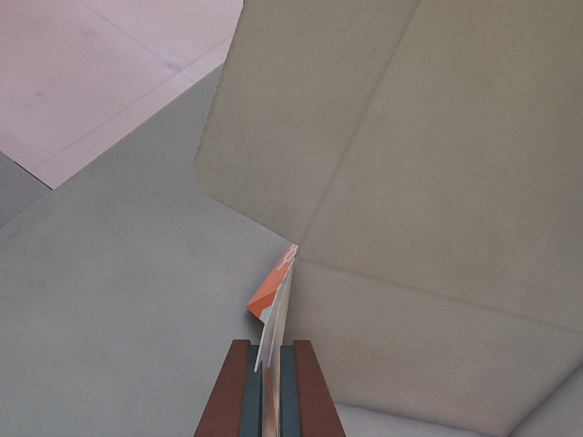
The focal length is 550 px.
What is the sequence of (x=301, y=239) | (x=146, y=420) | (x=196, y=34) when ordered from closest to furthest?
(x=301, y=239)
(x=146, y=420)
(x=196, y=34)

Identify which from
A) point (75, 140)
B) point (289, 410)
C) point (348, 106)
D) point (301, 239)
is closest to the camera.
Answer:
point (289, 410)

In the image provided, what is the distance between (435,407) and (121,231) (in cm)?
16.4

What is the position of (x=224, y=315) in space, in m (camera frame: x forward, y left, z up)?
(0.259, 0.032, -0.046)

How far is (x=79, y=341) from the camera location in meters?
0.228

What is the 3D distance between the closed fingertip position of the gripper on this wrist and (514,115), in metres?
0.086

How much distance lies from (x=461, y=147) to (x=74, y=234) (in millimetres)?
189

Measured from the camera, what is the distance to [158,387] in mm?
229

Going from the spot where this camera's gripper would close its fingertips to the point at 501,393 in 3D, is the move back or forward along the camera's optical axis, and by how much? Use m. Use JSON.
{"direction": "forward", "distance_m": 0.051}

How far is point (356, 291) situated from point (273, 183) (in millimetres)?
43

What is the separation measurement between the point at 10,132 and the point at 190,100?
1.112 m

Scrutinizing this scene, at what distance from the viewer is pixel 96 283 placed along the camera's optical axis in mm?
246

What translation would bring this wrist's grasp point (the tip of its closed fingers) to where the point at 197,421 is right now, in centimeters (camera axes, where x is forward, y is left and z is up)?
(9.8, 3.4, -4.5)

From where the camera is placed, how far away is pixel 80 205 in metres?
0.265

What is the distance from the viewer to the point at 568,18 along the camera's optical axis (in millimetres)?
122

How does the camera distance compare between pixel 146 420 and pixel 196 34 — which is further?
pixel 196 34

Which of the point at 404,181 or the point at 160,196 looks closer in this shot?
the point at 404,181

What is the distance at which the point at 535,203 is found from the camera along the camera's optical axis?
0.148 metres

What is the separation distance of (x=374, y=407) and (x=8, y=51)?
1.520m

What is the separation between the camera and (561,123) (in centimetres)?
13.7

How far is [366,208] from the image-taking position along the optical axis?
0.139 m

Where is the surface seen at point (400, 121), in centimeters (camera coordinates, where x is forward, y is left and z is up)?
(12.6, -2.5, 2.2)

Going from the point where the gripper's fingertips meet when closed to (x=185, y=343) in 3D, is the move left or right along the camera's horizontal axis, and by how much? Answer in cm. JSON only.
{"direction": "left", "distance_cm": 4.3}

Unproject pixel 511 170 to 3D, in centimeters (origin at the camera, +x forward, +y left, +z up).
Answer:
(14.1, -5.6, 1.2)

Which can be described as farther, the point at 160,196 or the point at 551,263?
the point at 160,196

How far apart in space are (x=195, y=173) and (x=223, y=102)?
0.019 metres

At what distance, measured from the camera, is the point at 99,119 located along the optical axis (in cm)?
137.6
